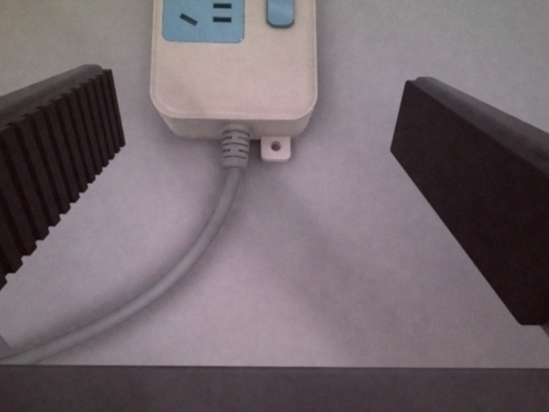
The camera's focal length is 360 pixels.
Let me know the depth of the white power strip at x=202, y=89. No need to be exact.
Maybe 0.15 m.
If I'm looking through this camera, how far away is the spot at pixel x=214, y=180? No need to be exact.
About 0.17 m from the camera.
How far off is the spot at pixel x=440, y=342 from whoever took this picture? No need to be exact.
Estimated at 0.17 m.
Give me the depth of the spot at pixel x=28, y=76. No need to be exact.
About 0.17 m from the camera.
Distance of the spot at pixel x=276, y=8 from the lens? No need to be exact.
0.15 m or so.
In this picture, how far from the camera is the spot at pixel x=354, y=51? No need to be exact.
It's roughly 0.18 m from the lens.
